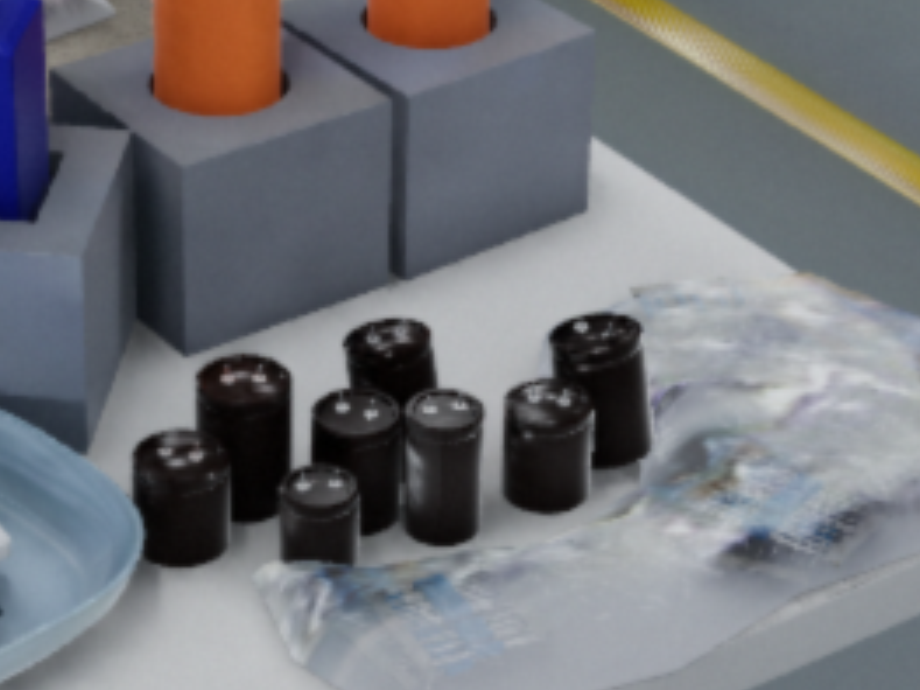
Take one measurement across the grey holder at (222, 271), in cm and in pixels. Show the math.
Real size ≈ 9.7 cm
Edge pixels: (133, 207), (391, 115)
Apparent size = √((391 - 133)² + (207 - 115)²) = 274 px
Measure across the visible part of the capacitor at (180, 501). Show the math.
Real size ≈ 4.5 cm
Edge pixels: (180, 428), (180, 567)
Apparent size = 567 - 428 = 139 px
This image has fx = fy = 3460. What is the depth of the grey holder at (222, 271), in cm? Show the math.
Distance = focal length · real size / apparent size = 3460 · 9.7 / 274 = 122.5 cm
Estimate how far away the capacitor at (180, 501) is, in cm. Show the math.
Distance = focal length · real size / apparent size = 3460 · 4.5 / 139 = 112.0 cm
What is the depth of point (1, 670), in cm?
103.5
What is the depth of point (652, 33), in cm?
301.7
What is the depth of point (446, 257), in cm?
127.8
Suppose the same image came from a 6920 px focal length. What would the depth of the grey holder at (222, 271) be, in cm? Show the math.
Distance = focal length · real size / apparent size = 6920 · 9.7 / 274 = 245.0 cm
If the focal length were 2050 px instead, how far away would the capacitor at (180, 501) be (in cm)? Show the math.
Distance = focal length · real size / apparent size = 2050 · 4.5 / 139 = 66.4 cm
